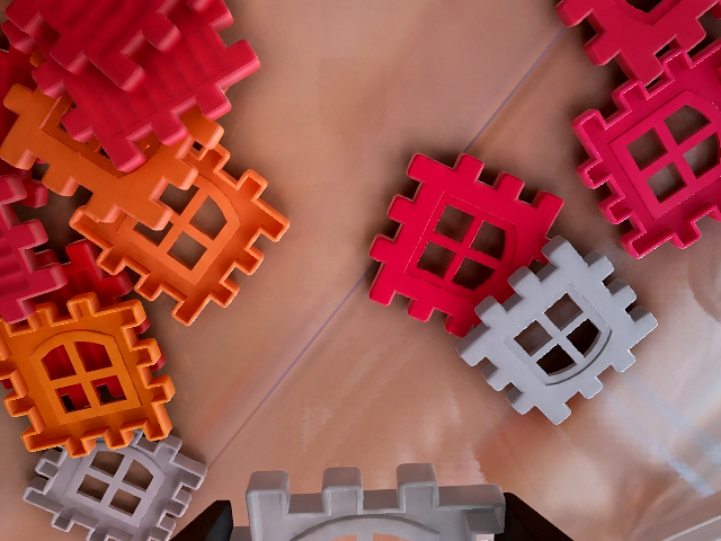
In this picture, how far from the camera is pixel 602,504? 20.6 cm.
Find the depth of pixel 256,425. 19.5 cm.
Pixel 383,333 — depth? 18.4 cm.
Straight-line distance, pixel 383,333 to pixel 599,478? 10.2 cm.
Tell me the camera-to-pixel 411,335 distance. 18.5 cm.
